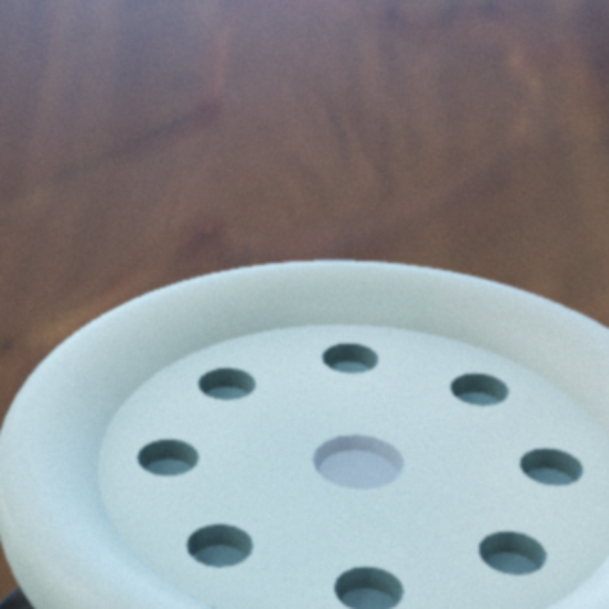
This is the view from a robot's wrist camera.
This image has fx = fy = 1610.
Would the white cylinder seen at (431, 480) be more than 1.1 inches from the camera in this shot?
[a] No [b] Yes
[b] Yes
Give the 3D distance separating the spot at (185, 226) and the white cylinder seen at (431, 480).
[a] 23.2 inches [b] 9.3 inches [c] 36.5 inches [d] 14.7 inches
[b] 9.3 inches
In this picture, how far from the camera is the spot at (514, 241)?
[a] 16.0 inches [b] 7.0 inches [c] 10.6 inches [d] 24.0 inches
[c] 10.6 inches
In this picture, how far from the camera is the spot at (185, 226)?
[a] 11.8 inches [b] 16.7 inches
[a] 11.8 inches
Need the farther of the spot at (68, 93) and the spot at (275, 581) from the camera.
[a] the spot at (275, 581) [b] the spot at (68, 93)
[b] the spot at (68, 93)
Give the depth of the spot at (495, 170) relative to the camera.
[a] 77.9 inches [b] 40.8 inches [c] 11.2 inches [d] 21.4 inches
[c] 11.2 inches
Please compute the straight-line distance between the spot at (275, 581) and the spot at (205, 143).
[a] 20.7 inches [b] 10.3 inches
[b] 10.3 inches
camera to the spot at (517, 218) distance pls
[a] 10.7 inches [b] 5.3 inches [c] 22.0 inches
[a] 10.7 inches
